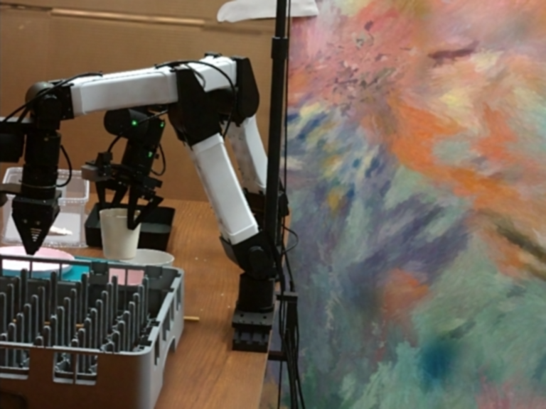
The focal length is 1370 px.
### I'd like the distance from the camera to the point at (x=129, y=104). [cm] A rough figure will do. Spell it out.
two hundred twenty-five centimetres

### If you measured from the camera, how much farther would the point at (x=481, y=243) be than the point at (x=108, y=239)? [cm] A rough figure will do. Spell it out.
one hundred centimetres

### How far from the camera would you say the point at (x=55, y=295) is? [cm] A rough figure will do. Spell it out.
two hundred thirty-six centimetres

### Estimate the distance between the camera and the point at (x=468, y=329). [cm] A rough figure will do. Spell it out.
three hundred fifty-two centimetres

